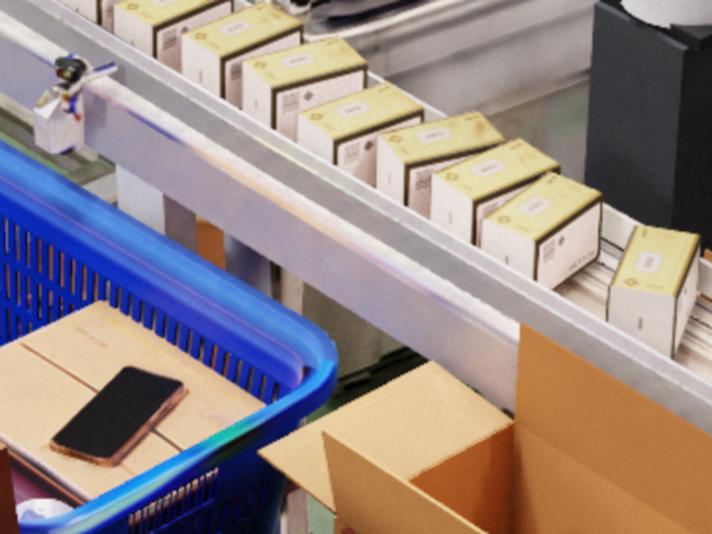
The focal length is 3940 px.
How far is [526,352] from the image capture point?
12.721ft

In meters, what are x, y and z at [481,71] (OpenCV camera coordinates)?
(0.166, -0.259, 5.219)

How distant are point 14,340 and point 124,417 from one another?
203 millimetres

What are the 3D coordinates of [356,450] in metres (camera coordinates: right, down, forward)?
(0.000, 0.172, 3.691)

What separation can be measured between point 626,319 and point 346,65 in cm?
50.5

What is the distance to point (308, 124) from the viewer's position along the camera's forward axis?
4.104 metres

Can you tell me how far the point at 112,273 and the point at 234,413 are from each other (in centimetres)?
25.3

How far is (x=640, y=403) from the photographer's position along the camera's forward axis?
12.379ft

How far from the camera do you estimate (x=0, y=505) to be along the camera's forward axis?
2975 mm

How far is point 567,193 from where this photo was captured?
399.3 cm

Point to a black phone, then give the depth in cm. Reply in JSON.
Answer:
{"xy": [102, 430], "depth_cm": 414.2}

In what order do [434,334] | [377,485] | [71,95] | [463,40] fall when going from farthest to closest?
1. [463,40]
2. [71,95]
3. [434,334]
4. [377,485]

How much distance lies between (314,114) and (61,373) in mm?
409

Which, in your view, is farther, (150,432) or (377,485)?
(150,432)

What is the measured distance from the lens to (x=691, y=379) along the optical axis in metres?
3.772

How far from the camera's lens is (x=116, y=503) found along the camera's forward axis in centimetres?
389.6

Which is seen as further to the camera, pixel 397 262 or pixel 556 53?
pixel 556 53

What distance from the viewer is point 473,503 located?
3943mm
